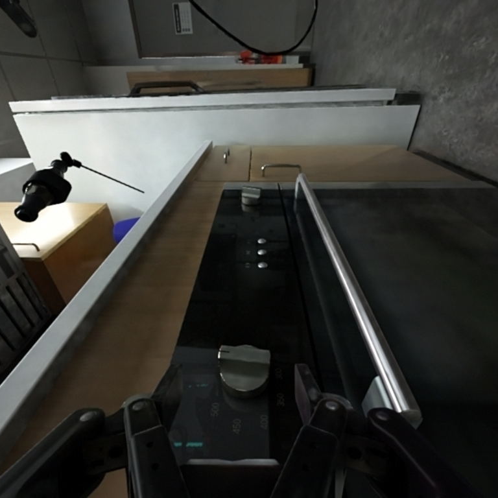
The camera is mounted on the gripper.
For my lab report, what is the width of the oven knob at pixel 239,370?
around 0.037 metres
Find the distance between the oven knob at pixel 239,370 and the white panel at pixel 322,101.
around 1.142 metres
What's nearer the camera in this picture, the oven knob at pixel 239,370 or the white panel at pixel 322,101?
the oven knob
